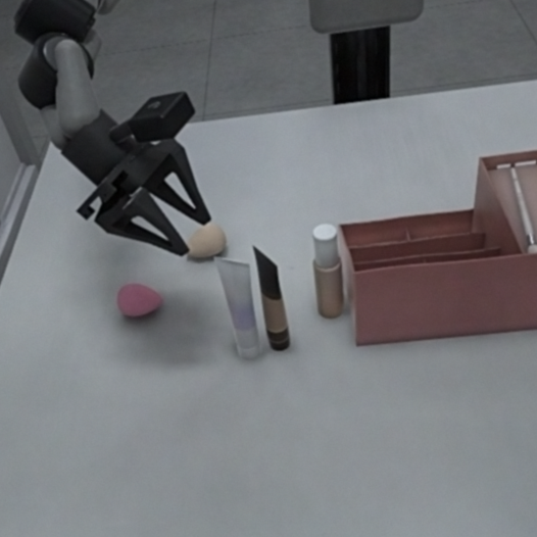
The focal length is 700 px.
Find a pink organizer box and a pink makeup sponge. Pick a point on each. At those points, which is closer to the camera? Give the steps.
Pink organizer box: at (440, 297), depth ≈ 70.2 cm
Pink makeup sponge: at (141, 295), depth ≈ 82.7 cm
Comparison: 70.2 < 82.7
Closer: pink organizer box
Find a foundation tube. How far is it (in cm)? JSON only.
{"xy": [271, 283], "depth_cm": 69.3}
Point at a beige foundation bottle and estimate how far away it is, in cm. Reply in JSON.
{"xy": [334, 276], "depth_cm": 74.4}
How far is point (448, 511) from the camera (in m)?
0.611
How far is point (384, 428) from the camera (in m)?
0.681
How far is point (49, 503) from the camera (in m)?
0.688
